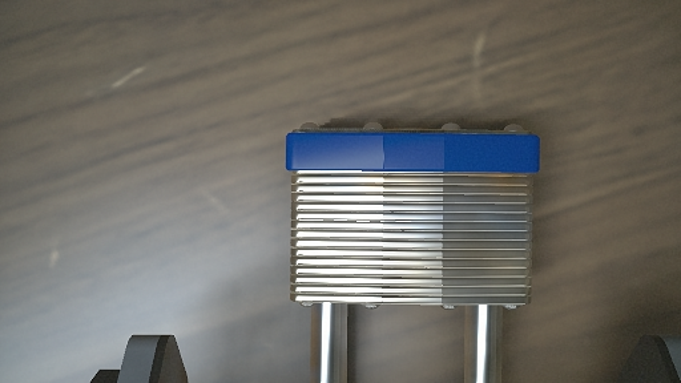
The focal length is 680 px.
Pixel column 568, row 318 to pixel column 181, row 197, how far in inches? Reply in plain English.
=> Pixel column 181, row 197 lies at a distance from pixel column 568, row 318 of about 3.8 inches.
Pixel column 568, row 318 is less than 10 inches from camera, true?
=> Yep.
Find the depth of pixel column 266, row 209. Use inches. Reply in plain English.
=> Pixel column 266, row 209 has a depth from the camera of 6.3 inches.
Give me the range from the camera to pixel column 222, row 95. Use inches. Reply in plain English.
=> Relative to the camera, pixel column 222, row 95 sits at a depth of 6.4 inches.
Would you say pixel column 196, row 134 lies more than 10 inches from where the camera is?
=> Nope.
